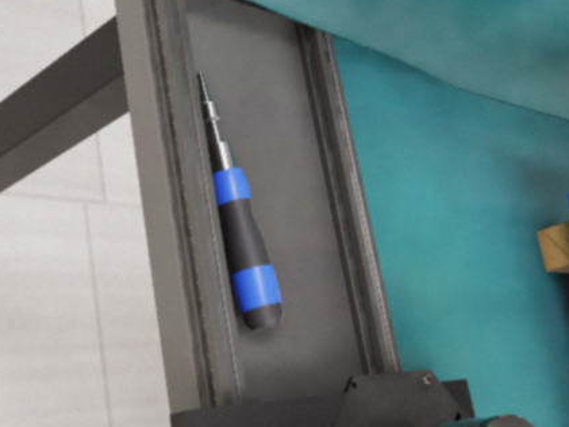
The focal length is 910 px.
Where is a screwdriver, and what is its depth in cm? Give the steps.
Position in the image: (239, 229)
Endpoints: (202, 73), (266, 328)
Apparent size = √((266 - 202)² + (328 - 73)²) = 263 px
Real size ≈ 17.4 cm
Distance from the camera = focal length · real size / apparent size = 910 · 17.4 / 263 = 60.2 cm
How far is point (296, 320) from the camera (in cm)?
60.8
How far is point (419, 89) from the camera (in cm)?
82.4
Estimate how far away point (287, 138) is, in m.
0.665
